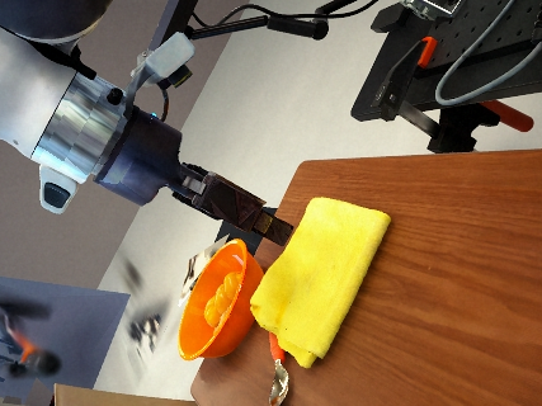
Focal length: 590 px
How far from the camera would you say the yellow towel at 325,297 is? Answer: approximately 0.554 m
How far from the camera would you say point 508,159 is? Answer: approximately 0.449 m
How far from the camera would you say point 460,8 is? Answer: approximately 0.667 m
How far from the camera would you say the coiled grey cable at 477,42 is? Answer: approximately 0.596 m
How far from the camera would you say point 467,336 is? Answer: approximately 0.399 m
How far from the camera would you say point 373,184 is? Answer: approximately 0.604 m
